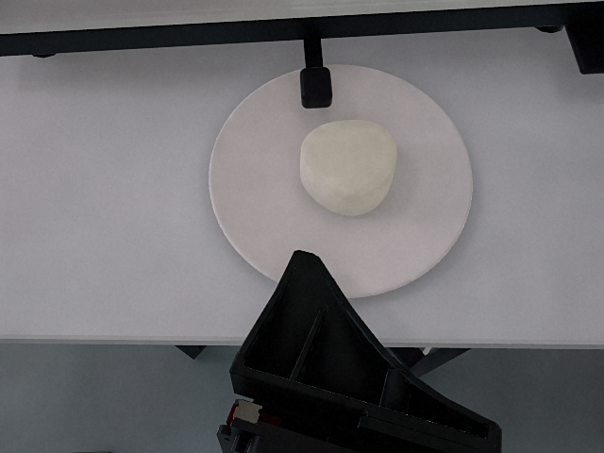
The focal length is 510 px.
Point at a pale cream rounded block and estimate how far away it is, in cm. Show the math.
Location: (331, 158)
Endpoints: (348, 120), (348, 216)
Apparent size = 216 - 120 = 96 px
Actual size ≈ 5.6 cm
Distance = focal length × actual size / apparent size = 510 × 5.6 / 96 = 29.8 cm
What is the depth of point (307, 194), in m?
0.312
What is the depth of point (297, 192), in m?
0.312
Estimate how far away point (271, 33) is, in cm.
31.4
